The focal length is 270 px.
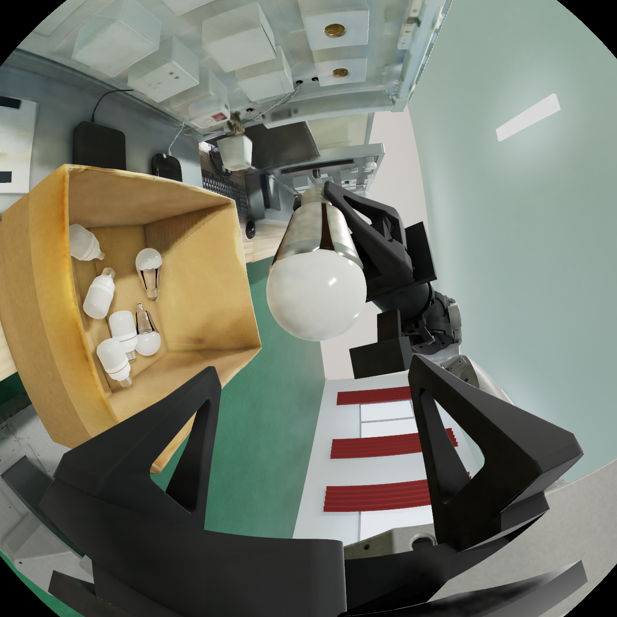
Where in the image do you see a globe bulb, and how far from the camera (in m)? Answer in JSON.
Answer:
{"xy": [150, 262], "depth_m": 0.488}

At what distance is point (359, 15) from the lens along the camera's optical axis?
199 mm

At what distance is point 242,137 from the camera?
49.4 cm

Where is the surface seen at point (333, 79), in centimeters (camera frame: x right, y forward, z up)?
(4.4, 37.1, 41.6)

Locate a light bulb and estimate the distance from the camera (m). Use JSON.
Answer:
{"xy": [312, 289], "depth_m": 0.133}

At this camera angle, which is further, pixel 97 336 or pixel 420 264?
pixel 97 336

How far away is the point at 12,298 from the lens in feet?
0.570

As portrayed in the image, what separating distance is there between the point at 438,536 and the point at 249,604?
0.276ft

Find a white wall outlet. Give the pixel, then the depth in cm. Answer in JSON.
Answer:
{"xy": [163, 65], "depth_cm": 23.8}

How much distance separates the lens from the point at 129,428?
6.0cm

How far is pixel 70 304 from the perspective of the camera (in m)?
0.158

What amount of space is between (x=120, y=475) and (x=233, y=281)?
1.659 ft

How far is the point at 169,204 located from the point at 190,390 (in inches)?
16.79

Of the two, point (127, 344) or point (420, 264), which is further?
point (127, 344)

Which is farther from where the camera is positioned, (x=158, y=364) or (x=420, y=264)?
(x=158, y=364)

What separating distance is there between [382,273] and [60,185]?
10.87 inches

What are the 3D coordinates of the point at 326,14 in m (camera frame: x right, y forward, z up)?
(0.021, 0.198, 0.369)

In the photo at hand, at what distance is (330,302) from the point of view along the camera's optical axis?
0.134 m

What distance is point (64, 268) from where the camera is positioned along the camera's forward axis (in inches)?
6.04

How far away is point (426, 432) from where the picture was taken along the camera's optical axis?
92 millimetres
